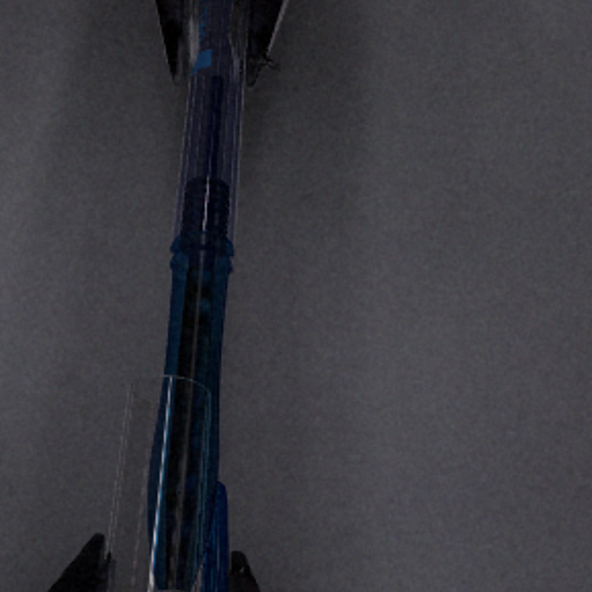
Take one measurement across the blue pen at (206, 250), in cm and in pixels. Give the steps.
Real size ≈ 1.0 cm
Endpoints: (170, 248), (235, 252)
Size in the image = √((235 - 170)² + (252 - 248)²) = 65 px
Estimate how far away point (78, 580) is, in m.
0.09
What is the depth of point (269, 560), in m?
0.15
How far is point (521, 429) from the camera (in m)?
0.16
